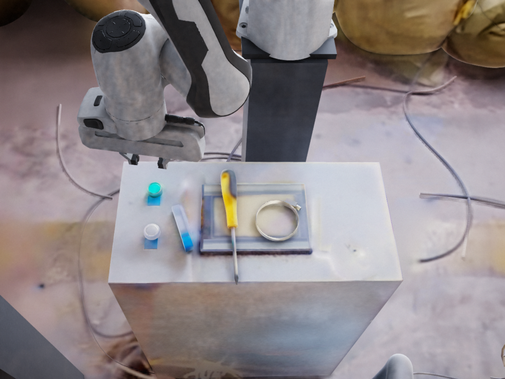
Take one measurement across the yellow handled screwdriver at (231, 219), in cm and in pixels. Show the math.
True size ≈ 22.2 cm
Edge pixels: (227, 168), (236, 284)
Size in the image = √((236 - 227)² + (284 - 168)²) = 116 px
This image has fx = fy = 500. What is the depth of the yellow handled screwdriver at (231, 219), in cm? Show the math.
Distance from the camera = focal length · true size / size in the image = 500 · 22.2 / 116 = 95.7 cm
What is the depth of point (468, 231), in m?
1.827
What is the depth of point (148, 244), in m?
0.901
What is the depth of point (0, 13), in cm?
214.2
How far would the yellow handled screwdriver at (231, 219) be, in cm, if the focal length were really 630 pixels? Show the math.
Distance from the camera = focal length · true size / size in the image = 630 · 22.2 / 116 = 120.6 cm
